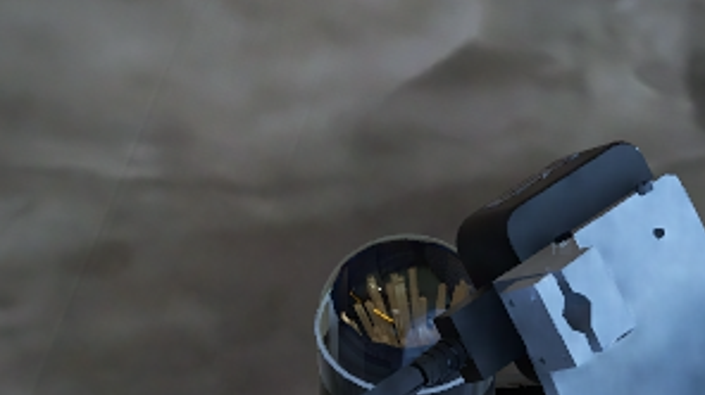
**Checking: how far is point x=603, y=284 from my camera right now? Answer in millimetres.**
around 703 millimetres

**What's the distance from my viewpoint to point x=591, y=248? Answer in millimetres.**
around 703 millimetres

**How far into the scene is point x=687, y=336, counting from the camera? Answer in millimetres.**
around 739 millimetres

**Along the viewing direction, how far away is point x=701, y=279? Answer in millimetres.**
around 743 millimetres

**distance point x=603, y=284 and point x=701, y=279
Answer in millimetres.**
around 47 millimetres

